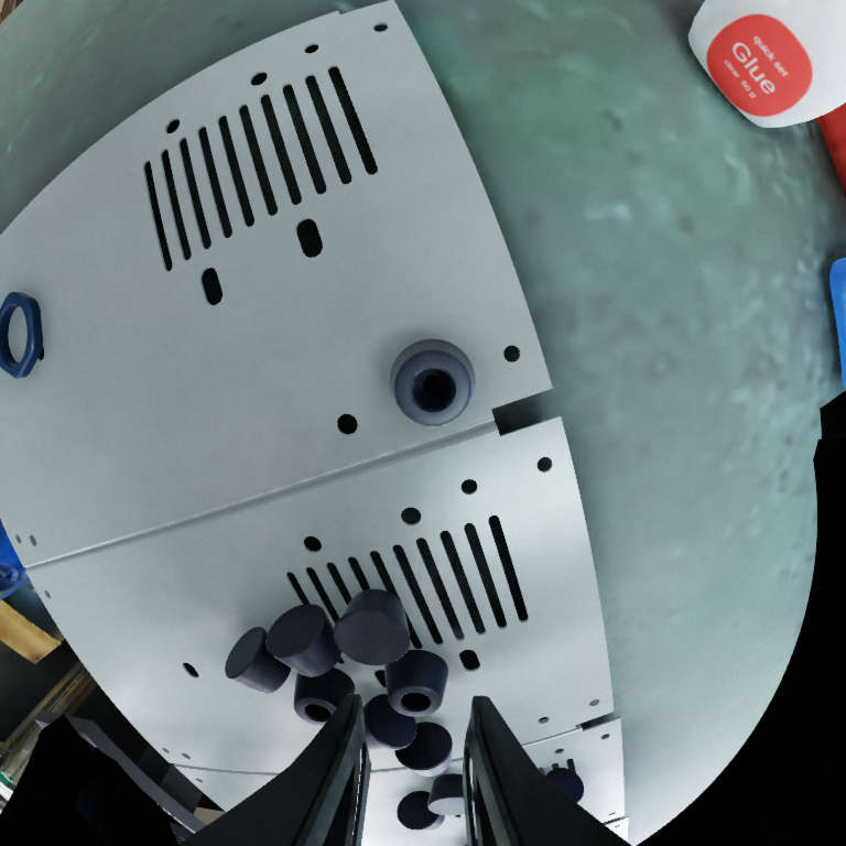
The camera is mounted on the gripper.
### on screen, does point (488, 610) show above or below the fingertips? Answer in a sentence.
In the picture, point (488, 610) is above the fingertips.

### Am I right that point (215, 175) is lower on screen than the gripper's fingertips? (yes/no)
No.

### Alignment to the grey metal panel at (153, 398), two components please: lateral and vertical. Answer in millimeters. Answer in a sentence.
66 millimetres to the left and 78 millimetres up should do it.

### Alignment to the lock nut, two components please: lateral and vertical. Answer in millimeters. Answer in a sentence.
119 millimetres to the left and 110 millimetres up should do it.

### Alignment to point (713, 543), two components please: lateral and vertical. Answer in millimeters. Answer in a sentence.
94 millimetres to the right and 32 millimetres up should do it.

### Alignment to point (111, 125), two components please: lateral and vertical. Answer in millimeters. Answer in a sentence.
97 millimetres to the left and 167 millimetres up should do it.

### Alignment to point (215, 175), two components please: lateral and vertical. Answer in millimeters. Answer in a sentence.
53 millimetres to the left and 137 millimetres up should do it.

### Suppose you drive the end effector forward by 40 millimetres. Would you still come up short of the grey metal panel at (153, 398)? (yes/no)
No

